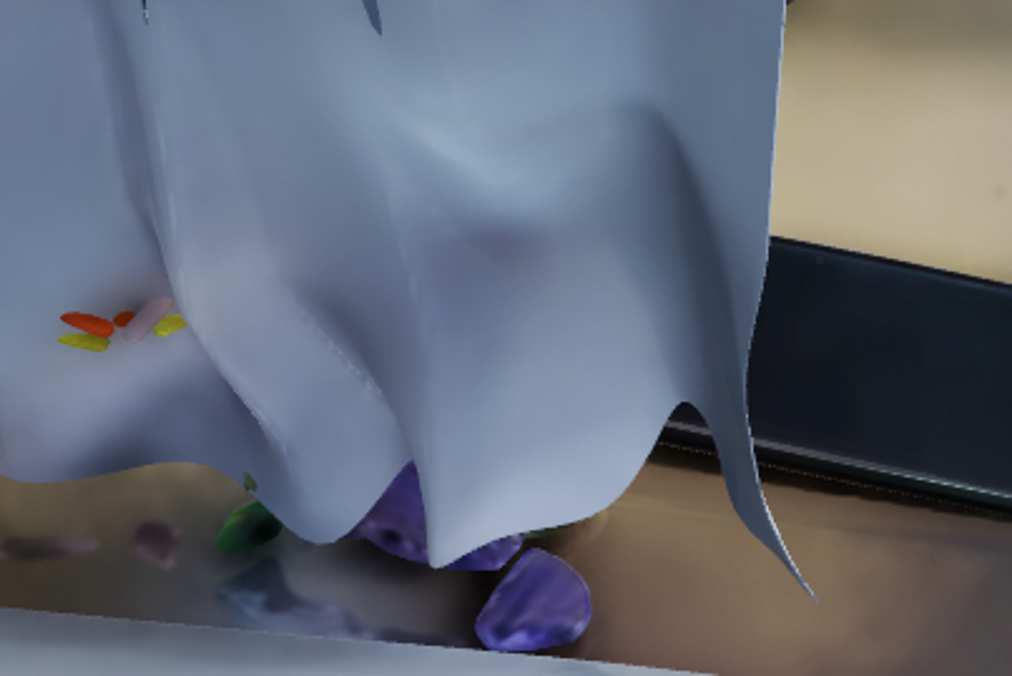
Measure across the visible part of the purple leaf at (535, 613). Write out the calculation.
True size ≈ 2.8 cm
Opposite edges: (502, 580), (564, 643)
Size in the image = √((564 − 502)² + (643 − 580)²) = 88 px
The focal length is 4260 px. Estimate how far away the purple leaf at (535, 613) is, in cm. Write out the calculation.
Distance from the camera = focal length × true size ÷ size in the image = 4260 × 2.8 ÷ 88 = 135.5 cm
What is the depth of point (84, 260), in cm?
124.0
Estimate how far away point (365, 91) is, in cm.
108.2
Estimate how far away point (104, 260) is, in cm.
124.4
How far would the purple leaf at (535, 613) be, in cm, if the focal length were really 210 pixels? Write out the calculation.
Distance from the camera = focal length × true size ÷ size in the image = 210 × 2.8 ÷ 88 = 6.7 cm
